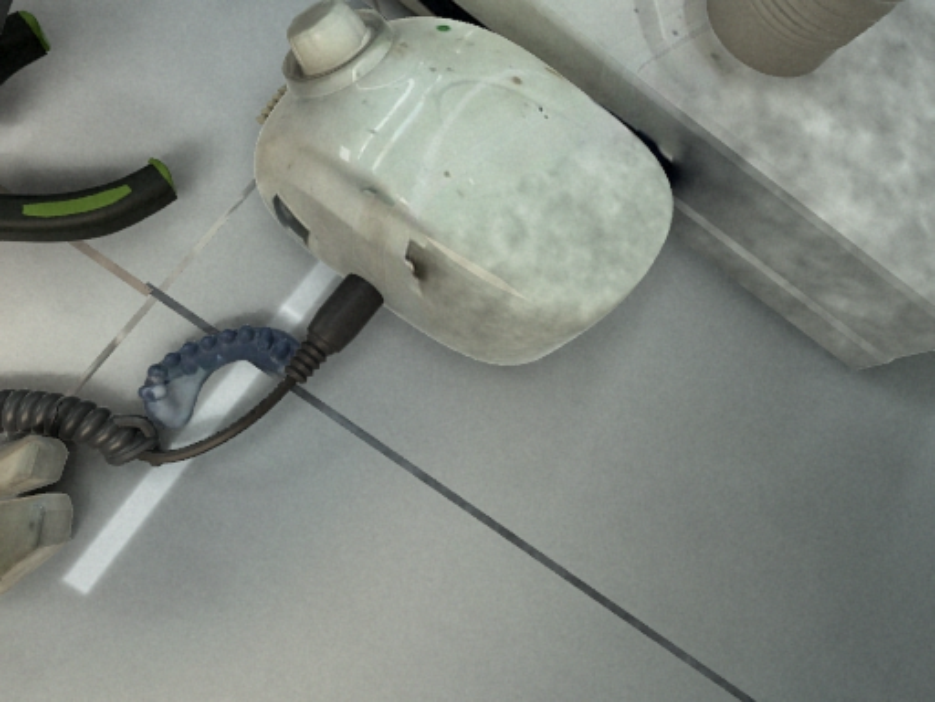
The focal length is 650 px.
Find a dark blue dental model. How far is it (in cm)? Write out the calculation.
Pixel: (172, 381)
Edge pixels: (142, 404), (289, 332)
Span in pixels = sqrt((289 - 142)**2 + (404 - 332)**2) = 164 px
Real span ~ 5.6 cm
Depth = focal length * real span / span in pixels = 650 * 5.6 / 164 = 22.2 cm
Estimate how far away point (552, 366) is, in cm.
27.8
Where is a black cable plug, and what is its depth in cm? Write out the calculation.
Pixel: (355, 293)
Edge pixels: (292, 377), (370, 283)
Span in pixels = sqrt((370 - 292)**2 + (377 - 283)**2) = 122 px
Real span ~ 4.3 cm
Depth = focal length * real span / span in pixels = 650 * 4.3 / 122 = 22.9 cm
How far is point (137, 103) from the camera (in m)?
0.258
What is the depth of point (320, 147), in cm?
21.7
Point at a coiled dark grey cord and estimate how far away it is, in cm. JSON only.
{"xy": [48, 410], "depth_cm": 21.5}
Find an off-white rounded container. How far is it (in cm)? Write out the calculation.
Pixel: (461, 187)
Edge pixels: (285, 59), (626, 297)
Span in pixels = sqrt((626 - 285)**2 + (297 - 59)**2) = 416 px
Real span ~ 14.6 cm
Depth = focal length * real span / span in pixels = 650 * 14.6 / 416 = 22.8 cm
